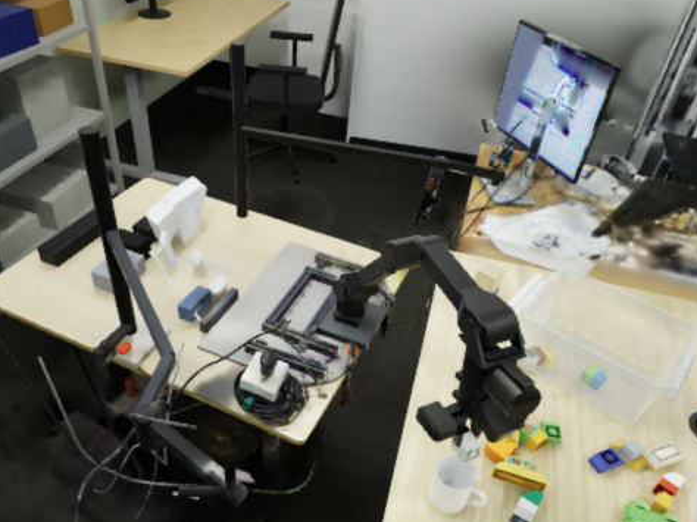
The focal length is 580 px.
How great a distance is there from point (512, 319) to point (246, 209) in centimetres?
107.4

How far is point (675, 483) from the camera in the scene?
109.4 cm

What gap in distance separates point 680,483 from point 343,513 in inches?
43.86

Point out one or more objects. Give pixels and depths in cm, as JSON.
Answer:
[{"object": "long black block", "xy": [61, 249], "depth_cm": 148.3}, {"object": "clear storage box", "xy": [635, 352], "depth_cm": 137.1}, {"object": "long yellow block", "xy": [510, 469], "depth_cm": 108.5}, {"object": "white mug", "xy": [447, 478], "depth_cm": 108.3}]

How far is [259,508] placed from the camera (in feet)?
5.849

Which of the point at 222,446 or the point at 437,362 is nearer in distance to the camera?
the point at 437,362

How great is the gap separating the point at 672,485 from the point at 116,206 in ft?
5.151

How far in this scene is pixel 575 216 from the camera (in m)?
2.076

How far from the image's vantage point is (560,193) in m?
2.202

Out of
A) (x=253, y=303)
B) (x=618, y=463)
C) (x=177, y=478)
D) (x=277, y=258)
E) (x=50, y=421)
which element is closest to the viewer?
(x=618, y=463)

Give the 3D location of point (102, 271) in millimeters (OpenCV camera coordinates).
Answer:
(-608, 26, 1412)

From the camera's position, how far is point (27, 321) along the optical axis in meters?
1.344

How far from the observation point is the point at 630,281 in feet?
5.934

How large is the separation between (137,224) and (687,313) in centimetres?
147.7

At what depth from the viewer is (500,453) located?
3.646ft

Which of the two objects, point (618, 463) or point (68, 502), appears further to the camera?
point (68, 502)

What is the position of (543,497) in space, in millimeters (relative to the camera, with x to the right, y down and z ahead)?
(362, 441, 1081)

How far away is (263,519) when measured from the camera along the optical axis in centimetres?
185.9
